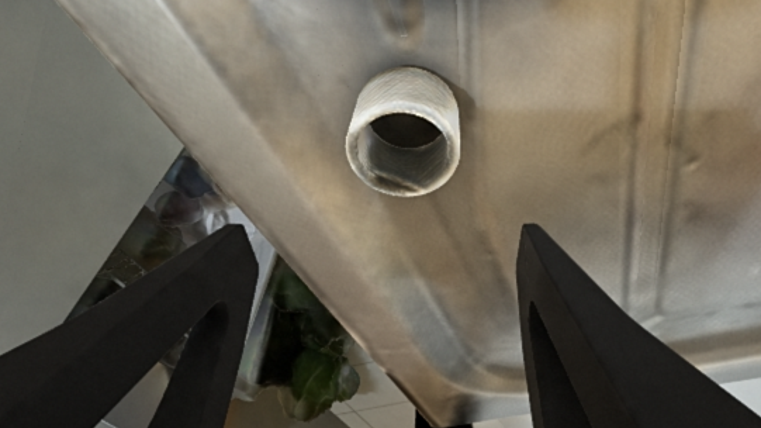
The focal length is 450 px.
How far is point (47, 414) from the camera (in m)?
0.047
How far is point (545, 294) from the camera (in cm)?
7.1
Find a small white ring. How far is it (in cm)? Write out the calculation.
Position in the image: (421, 175)
Endpoints: (403, 67), (403, 195)
Apparent size = 195 - 67 = 128 px
True size ≈ 3.4 cm
Distance from the camera = focal length · true size / apparent size = 450 · 3.4 / 128 = 12.0 cm
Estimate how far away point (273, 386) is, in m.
1.480
